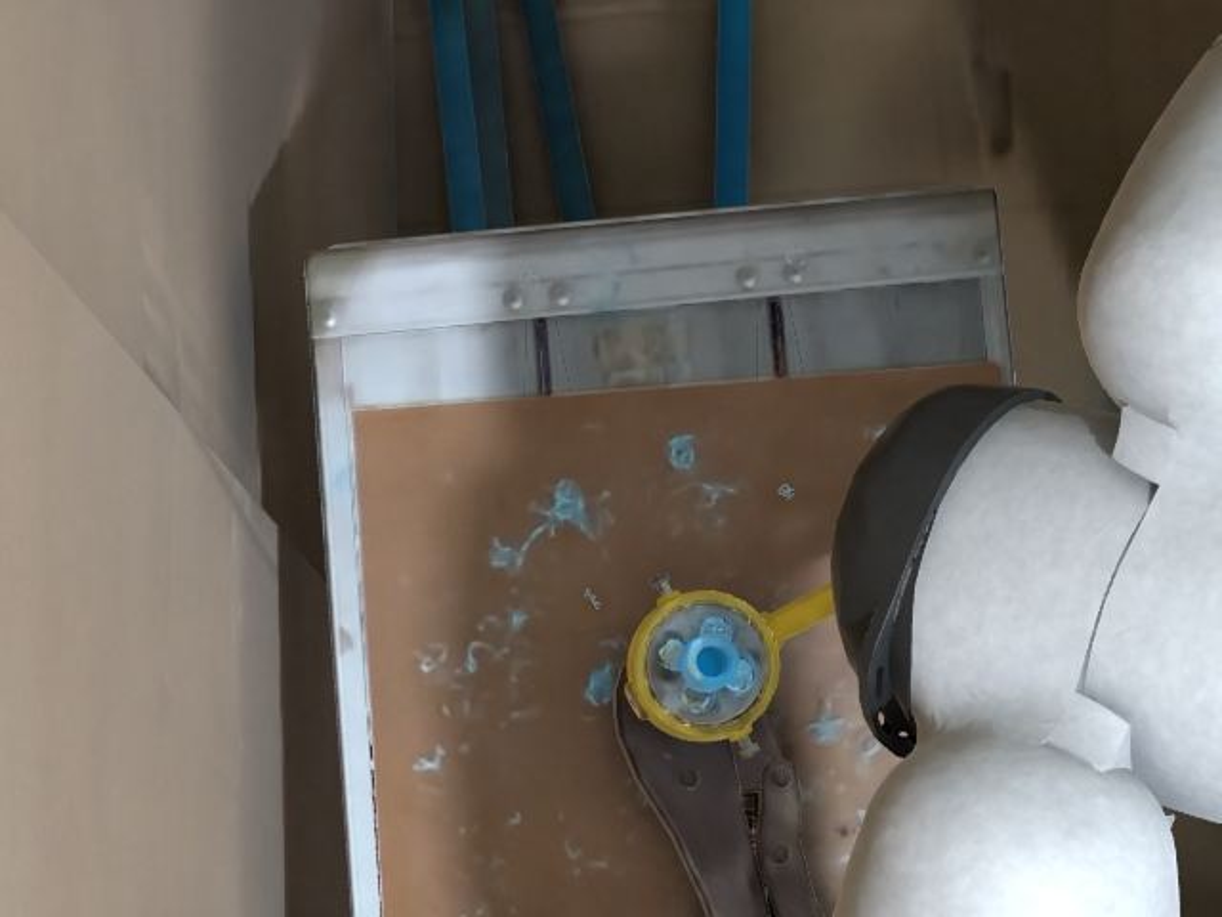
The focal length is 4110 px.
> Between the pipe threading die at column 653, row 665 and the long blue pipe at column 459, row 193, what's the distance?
3 feet
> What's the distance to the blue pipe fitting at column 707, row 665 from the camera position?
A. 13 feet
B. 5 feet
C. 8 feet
B. 5 feet
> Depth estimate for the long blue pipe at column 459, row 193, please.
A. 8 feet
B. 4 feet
A. 8 feet
